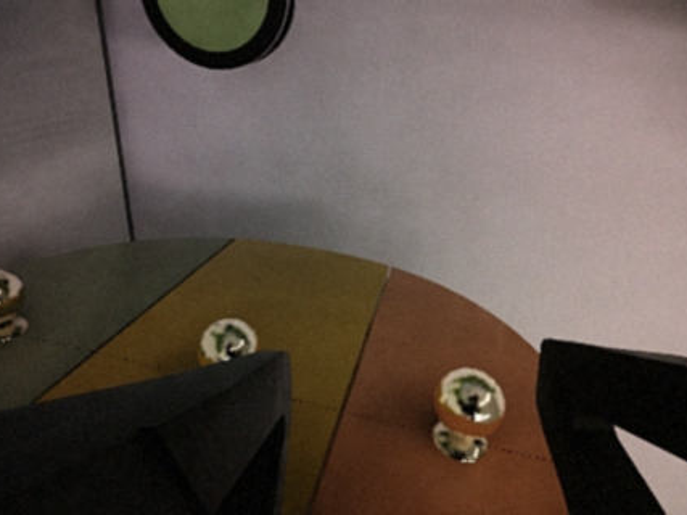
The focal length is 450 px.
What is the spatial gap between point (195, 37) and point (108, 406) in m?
0.180

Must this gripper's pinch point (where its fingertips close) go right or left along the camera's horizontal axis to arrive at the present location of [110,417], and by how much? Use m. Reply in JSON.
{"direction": "left", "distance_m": 0.026}

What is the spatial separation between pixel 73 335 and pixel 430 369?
0.128m

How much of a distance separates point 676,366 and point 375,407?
0.101 metres

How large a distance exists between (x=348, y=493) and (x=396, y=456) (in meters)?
0.018

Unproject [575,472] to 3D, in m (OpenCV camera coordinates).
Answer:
(0.036, 0.034, 0.072)

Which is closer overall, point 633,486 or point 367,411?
point 633,486

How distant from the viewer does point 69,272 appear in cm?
20.2

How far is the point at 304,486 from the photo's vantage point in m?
0.114

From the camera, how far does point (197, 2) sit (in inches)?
6.81

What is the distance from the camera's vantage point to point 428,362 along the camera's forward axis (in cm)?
16.4

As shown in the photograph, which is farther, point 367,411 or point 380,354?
point 380,354

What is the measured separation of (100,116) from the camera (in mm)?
266

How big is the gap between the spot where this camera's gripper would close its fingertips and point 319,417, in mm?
58

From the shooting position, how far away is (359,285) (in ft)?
0.698

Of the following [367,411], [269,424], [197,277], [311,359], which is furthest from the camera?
[197,277]

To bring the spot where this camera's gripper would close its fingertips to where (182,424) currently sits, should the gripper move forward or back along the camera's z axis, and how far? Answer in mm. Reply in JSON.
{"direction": "back", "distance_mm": 57}

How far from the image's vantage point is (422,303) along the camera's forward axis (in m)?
0.202

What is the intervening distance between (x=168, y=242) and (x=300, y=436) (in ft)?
0.490

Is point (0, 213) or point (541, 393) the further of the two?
point (0, 213)

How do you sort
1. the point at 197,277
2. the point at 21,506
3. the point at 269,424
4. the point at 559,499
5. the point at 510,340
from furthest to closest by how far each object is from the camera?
the point at 197,277 → the point at 510,340 → the point at 559,499 → the point at 269,424 → the point at 21,506

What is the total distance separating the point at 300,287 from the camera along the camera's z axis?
0.207 metres

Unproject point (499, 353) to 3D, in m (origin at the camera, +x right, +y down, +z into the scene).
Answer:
(0.059, 0.036, 0.173)

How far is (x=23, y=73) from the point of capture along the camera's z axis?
0.214 m

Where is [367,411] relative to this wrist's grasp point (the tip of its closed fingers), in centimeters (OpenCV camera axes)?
(-0.4, 2.4, 5.4)

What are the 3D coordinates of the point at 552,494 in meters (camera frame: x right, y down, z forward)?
(0.054, 0.062, 0.118)

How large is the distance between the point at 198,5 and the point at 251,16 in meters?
0.020
